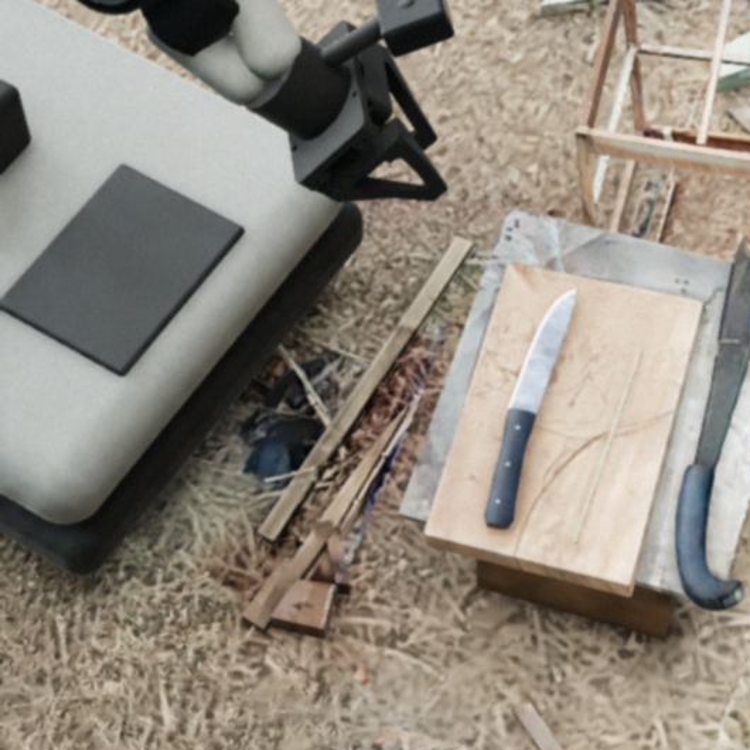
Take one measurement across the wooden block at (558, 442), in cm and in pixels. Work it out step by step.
True size ≈ 29.4 cm
Edges: (525, 571), (600, 280)
Apparent size = √((600 − 525)² + (571 − 280)²) = 301 px
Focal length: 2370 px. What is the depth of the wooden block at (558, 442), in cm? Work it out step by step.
Distance = focal length × true size / apparent size = 2370 × 29.4 / 301 = 231.5 cm
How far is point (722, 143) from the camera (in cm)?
257.3
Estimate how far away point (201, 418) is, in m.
2.313
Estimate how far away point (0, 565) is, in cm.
233.9
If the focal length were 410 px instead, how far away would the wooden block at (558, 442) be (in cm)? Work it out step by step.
Distance = focal length × true size / apparent size = 410 × 29.4 / 301 = 40.0 cm
